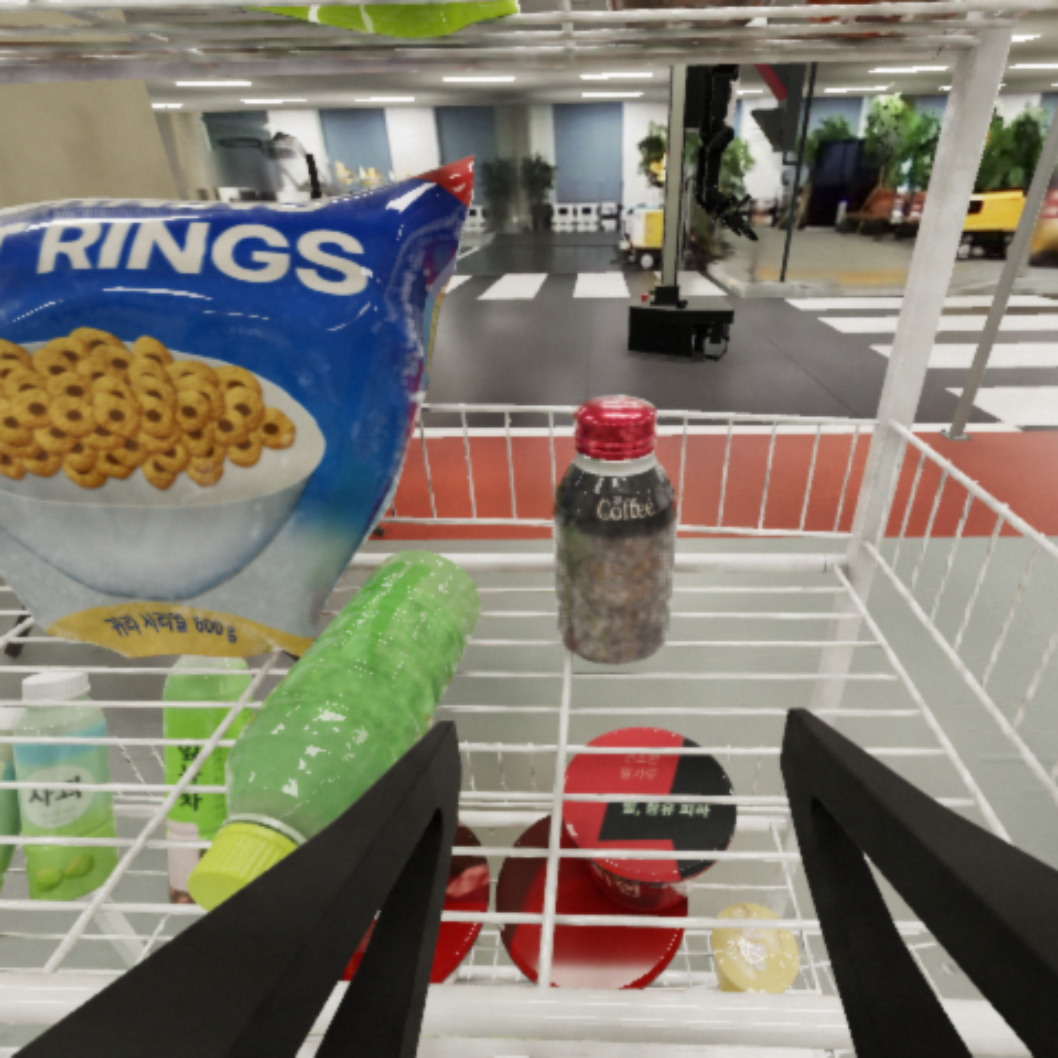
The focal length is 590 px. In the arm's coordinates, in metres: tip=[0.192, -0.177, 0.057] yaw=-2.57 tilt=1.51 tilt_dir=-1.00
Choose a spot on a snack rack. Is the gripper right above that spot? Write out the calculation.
Snack rack: at (558, 1006)
Going straight down, the gripper lands at: (613, 1039)
Offset right in the image ≈ -0.015 m
Offset up in the image ≈ 0.006 m
Image right, in the arm's axes = (cos(yaw), sin(yaw)) = (cos(-2.57), sin(-2.57)) = (-0.841, -0.541)
Image up, in the arm's axes = (-sin(yaw), cos(yaw)) = (0.541, -0.841)
Move = offset right · image right + offset up · image up = -0.015 · (-0.841, -0.541) + 0.006 · (0.541, -0.841) = (0.016, 0.003) m
Goal = tip + move = (0.192, -0.177) + (0.016, 0.003) = (0.208, -0.174) m
Length of the move = √(0.016² + 0.003²) = 0.016 m
Lined up (within 0.02 m)? 0.016 < 0.02, so yes
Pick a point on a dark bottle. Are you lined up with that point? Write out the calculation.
Dark bottle: at (611, 618)
Going straight down, the gripper lands at: (613, 1039)
Offset right in the image ≈ 0.006 m
Offset up in the image ≈ 0.152 m
Image right, in the arm's axes = (cos(yaw), sin(yaw)) = (cos(-2.57), sin(-2.57)) = (-0.841, -0.541)
Image up, in the arm's axes = (-sin(yaw), cos(yaw)) = (0.541, -0.841)
Move = offset right · image right + offset up · image up = 0.006 · (-0.841, -0.541) + 0.152 · (0.541, -0.841) = (0.077, -0.131) m
Goal = tip + move = (0.192, -0.177) + (0.077, -0.131) = (0.269, -0.308) m
Length of the move = √(0.077² + (-0.131)²) = 0.152 m
Lined up (within 0.02 m)? 0.152 ≥ 0.02, so no
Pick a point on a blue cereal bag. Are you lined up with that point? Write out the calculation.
Blue cereal bag: at (131, 474)
Going straight down, the gripper lands at: (613, 1039)
Offset right in the image ≈ -0.217 m
Offset up in the image ≈ 0.175 m
Image right, in the arm's axes = (cos(yaw), sin(yaw)) = (cos(-2.57), sin(-2.57)) = (-0.841, -0.541)
Image up, in the arm's axes = (-sin(yaw), cos(yaw)) = (0.541, -0.841)
Move = offset right · image right + offset up · image up = -0.217 · (-0.841, -0.541) + 0.175 · (0.541, -0.841) = (0.277, -0.030) m
Goal = tip + move = (0.192, -0.177) + (0.277, -0.030) = (0.469, -0.207) m
Length of the move = √(0.277² + (-0.030)²) = 0.279 m
Lined up (within 0.02 m)? 0.279 ≥ 0.02, so no
